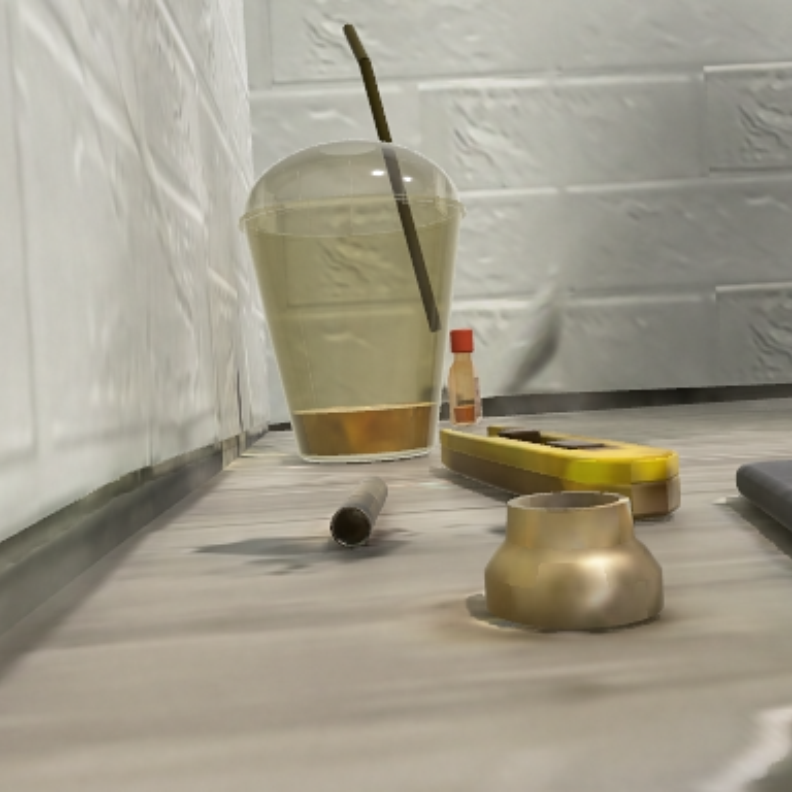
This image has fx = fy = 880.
Let me know the depth of the yellow utility knife.
[A] 229 mm
[B] 106 mm
[A]

In terms of distance to the camera, which is greater: the clear plastic drink cup at pixel (376, 269) or the small bottle at pixel (463, 403)?
[A] the clear plastic drink cup
[B] the small bottle
[B]

Estimate depth: the brass fitting at pixel (607, 584).
[A] 70 mm
[B] 27 mm
[C] 113 mm
[D] 43 mm
[C]

Planning a pinch grasp: is the brass fitting at pixel (607, 584) narrower than the 9.9 mm finger gap?
[A] No
[B] Yes
[A]

